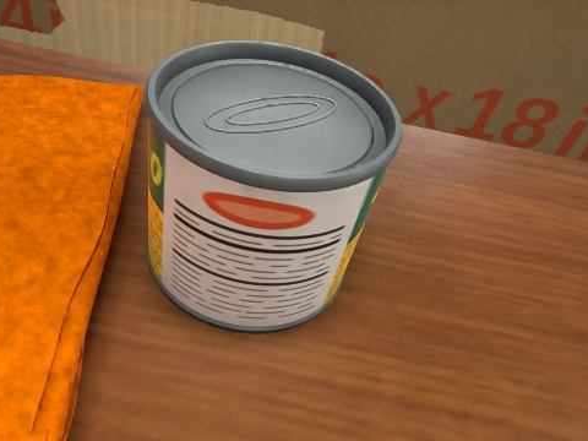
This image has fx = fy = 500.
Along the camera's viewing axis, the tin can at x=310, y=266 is 13 centimetres out.
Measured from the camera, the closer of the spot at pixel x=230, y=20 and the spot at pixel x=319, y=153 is the spot at pixel x=319, y=153.
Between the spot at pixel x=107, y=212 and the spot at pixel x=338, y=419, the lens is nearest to the spot at pixel x=338, y=419.
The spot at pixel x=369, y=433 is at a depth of 13 centimetres.
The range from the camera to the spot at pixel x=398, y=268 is 17 centimetres.
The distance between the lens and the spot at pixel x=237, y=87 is 13 centimetres.
